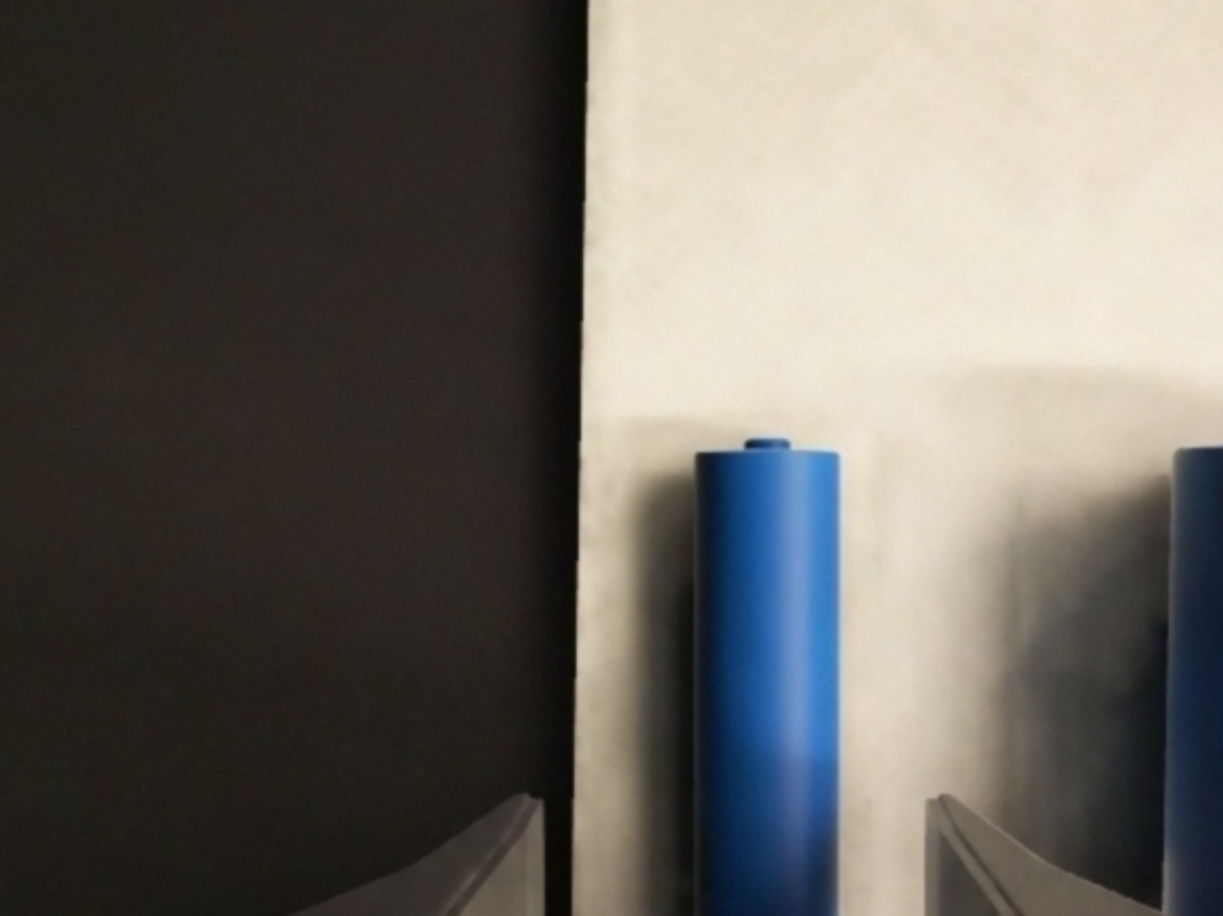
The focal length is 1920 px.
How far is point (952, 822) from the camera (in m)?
0.165
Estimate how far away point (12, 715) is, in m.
0.205
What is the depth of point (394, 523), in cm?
20.3
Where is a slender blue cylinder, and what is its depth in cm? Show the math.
Position in the image: (783, 611)
Opposite edges: (694, 705), (840, 705)
Apparent size = 840 - 694 = 146 px
Physical size ≈ 1.4 cm
Distance = focal length * physical size / apparent size = 1920 * 1.4 / 146 = 18.4 cm
